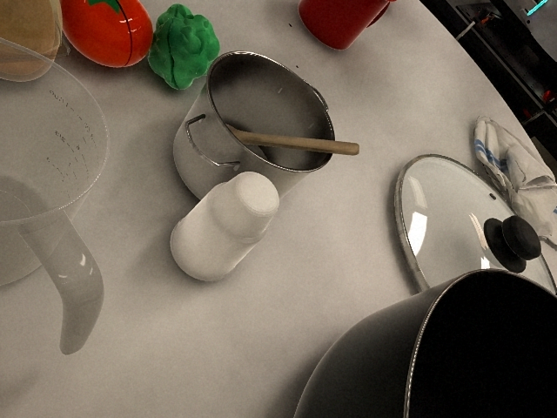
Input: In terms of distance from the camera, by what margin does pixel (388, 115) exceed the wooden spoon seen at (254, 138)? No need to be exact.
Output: 0.21 m more distance.
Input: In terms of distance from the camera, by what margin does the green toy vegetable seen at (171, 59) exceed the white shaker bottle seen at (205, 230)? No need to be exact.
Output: 0.08 m more distance.
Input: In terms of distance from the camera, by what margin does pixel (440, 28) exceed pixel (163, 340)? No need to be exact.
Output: 0.53 m more distance.
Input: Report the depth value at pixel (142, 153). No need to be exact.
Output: Approximately 0.27 m.
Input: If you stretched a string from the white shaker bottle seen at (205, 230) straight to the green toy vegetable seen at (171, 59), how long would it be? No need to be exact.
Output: It's about 0.15 m.
